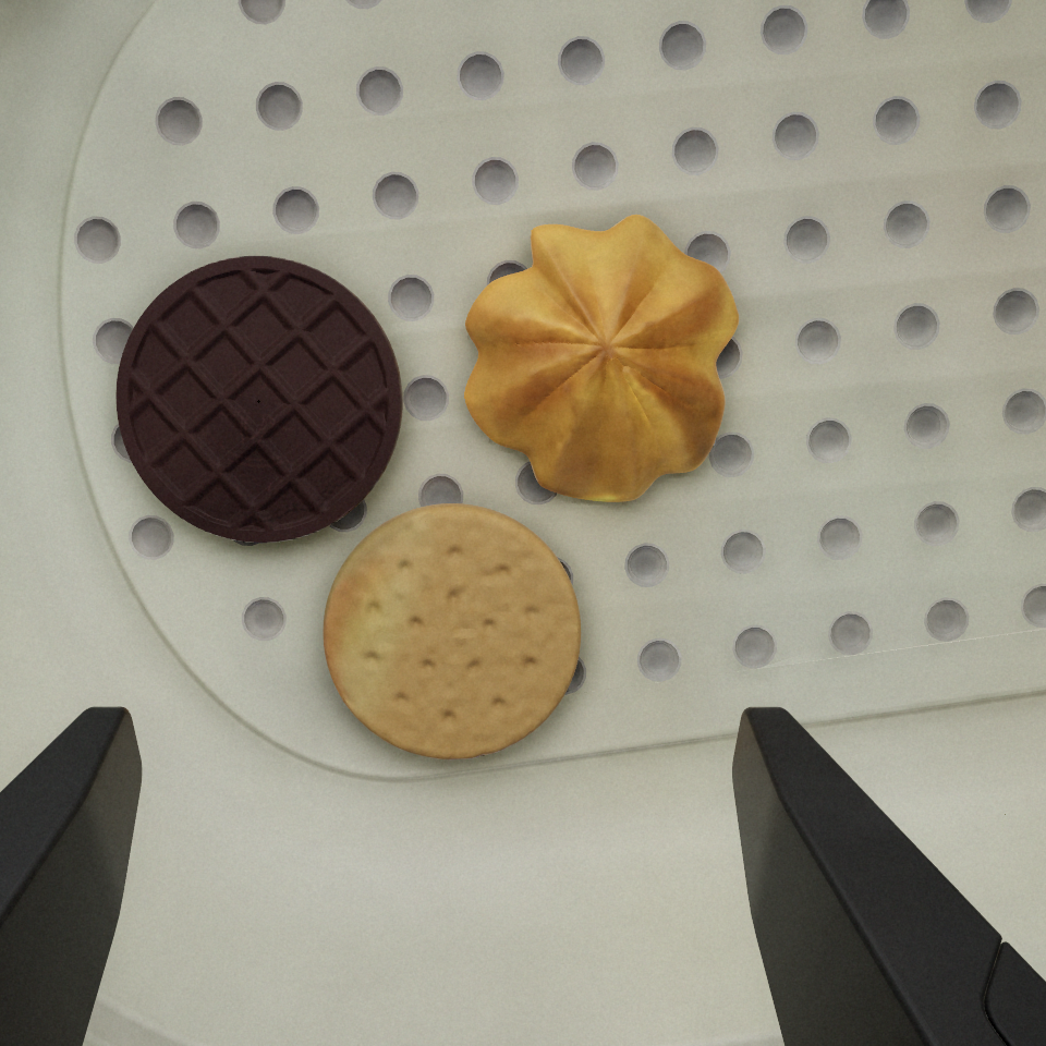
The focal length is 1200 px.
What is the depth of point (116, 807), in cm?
11.7
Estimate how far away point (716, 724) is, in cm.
19.9
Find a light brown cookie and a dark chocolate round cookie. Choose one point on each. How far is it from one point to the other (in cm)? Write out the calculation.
Light brown cookie: at (450, 587), depth ≈ 18.9 cm
Dark chocolate round cookie: at (269, 446), depth ≈ 18.8 cm
Offset in the image plane ≈ 3.6 cm
Depth offset = 18.9 - 18.8 = 0.1 cm
Distance = √(offset in the image plane² + depth offset²) = √(3.6² + 0.1²) = 3.6 cm
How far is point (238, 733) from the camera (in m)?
0.202
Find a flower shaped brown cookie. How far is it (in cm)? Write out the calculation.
Pixel: (608, 335)
Edge pixels: (503, 276), (713, 445)
Apparent span = √((713 - 503)² + (445 - 276)²) = 270 px
Actual span ≈ 4.2 cm
Depth = focal length · actual span / apparent span = 1200 · 4.2 / 270 = 18.7 cm
